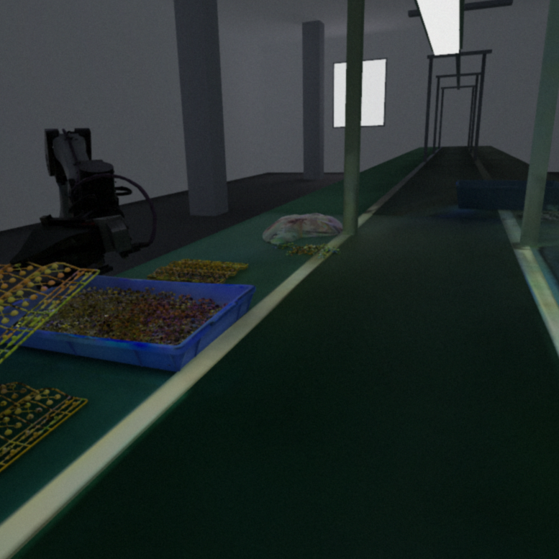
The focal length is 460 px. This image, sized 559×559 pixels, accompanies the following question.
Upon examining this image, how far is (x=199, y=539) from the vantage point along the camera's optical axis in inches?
17.68

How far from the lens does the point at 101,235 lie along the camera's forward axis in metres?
0.741

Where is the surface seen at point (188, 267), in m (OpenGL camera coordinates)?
(-0.267, 0.036, -1.344)

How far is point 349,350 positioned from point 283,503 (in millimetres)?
376

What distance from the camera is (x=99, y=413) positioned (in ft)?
2.164

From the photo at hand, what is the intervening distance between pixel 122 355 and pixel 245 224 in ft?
4.311

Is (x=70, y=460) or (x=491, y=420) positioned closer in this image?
(x=70, y=460)

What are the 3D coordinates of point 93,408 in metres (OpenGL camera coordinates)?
(-0.271, -0.188, -0.670)

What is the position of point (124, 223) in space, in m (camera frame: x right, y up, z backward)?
(-0.247, 0.089, -0.728)

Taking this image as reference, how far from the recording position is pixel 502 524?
0.463 m

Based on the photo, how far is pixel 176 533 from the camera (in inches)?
17.98

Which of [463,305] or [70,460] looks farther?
[463,305]

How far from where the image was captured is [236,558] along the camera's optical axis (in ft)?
1.408

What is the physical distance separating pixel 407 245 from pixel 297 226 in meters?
0.411

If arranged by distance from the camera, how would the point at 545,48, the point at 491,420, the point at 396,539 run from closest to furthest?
the point at 396,539, the point at 491,420, the point at 545,48

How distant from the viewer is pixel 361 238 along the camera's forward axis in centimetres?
170.9

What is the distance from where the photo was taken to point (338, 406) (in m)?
0.664

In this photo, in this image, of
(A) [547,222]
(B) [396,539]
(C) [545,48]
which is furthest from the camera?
(A) [547,222]

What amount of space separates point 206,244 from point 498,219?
1254mm

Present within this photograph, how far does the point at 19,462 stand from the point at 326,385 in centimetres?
42.4

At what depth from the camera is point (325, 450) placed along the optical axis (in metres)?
0.572

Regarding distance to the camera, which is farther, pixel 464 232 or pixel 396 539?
pixel 464 232

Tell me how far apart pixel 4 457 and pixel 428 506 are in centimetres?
50.1
